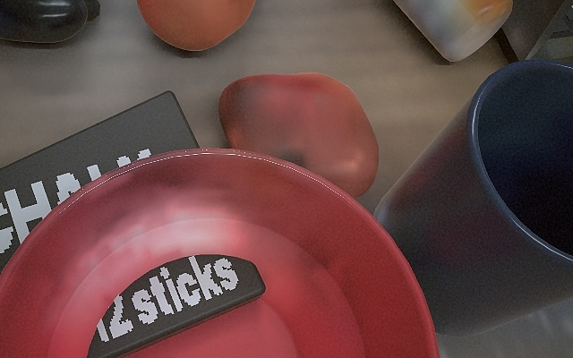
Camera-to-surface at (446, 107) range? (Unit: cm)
33.0
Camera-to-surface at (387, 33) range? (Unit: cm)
34.6
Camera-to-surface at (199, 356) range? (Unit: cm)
23.8
